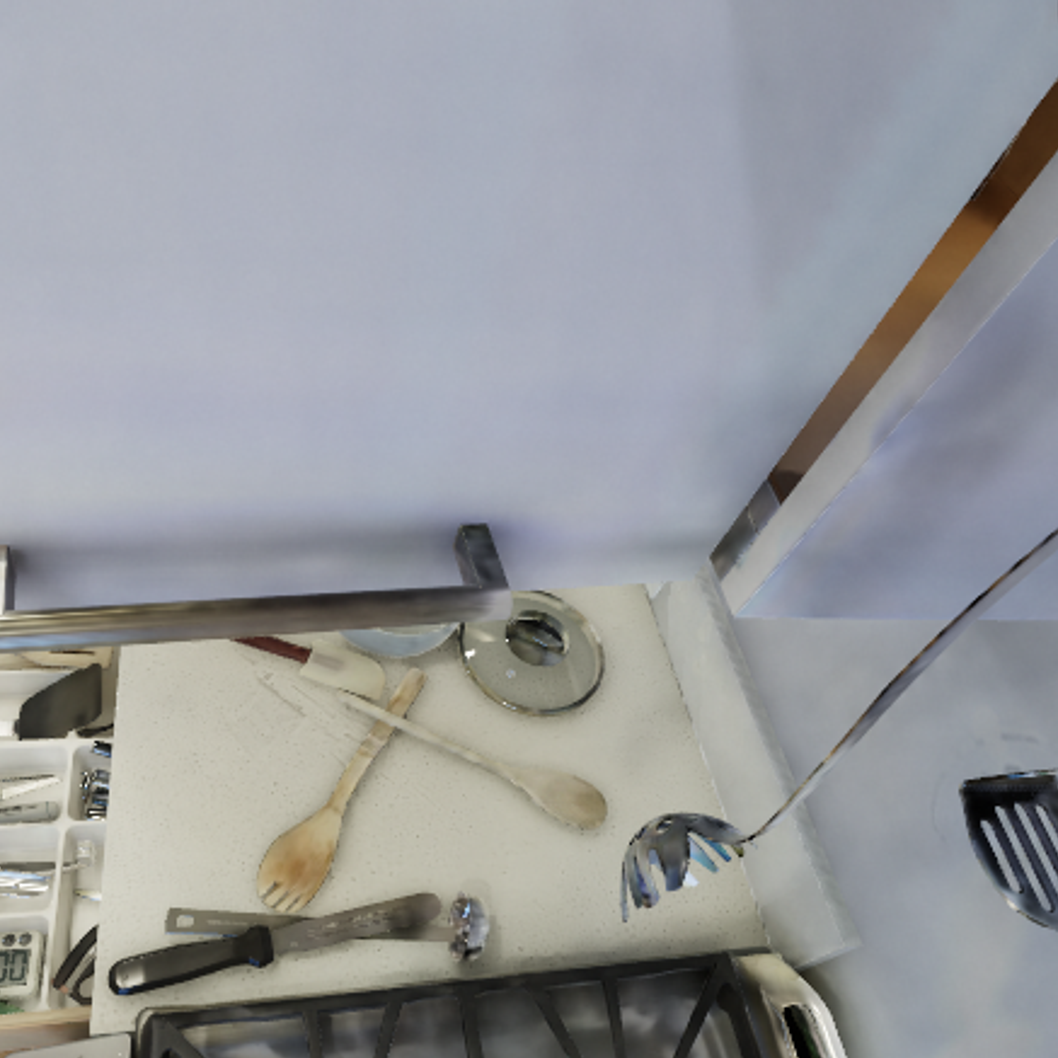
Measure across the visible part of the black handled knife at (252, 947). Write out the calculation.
Real size ≈ 28.8 cm
Edge pixels: (106, 978), (440, 908)
Apparent size = sqrt((440 - 106)^2 + (978 - 908)^2) = 341 px
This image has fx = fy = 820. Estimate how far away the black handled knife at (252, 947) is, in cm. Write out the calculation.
Distance = focal length * real size / apparent size = 820 * 28.8 / 341 = 69.3 cm
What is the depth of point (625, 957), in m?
0.777
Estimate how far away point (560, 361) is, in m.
0.246
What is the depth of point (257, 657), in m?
0.887
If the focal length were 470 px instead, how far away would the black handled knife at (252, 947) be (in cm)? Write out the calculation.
Distance = focal length * real size / apparent size = 470 * 28.8 / 341 = 39.7 cm
